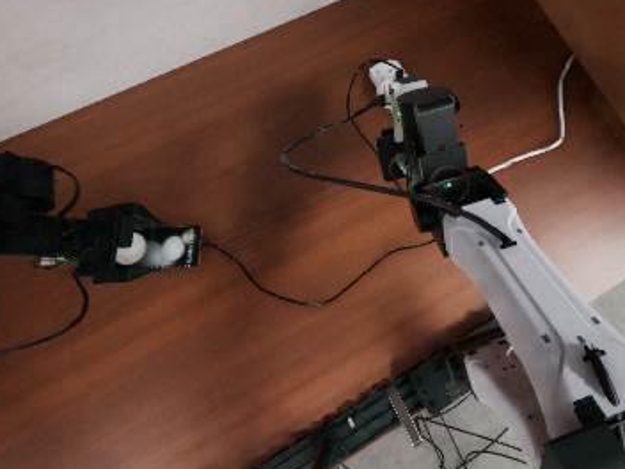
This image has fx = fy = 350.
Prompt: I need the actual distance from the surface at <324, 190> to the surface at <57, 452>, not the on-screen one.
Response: 579 millimeters

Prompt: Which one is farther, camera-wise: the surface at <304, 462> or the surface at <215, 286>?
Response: the surface at <215, 286>

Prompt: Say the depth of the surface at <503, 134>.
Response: 608 millimeters

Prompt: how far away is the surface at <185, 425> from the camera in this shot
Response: 659 millimeters

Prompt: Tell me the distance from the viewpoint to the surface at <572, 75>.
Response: 592 millimeters

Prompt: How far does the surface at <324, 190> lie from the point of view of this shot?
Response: 674 millimeters

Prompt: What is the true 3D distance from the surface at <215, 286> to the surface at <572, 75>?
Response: 829 millimeters

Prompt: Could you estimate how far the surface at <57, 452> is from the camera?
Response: 699 millimeters

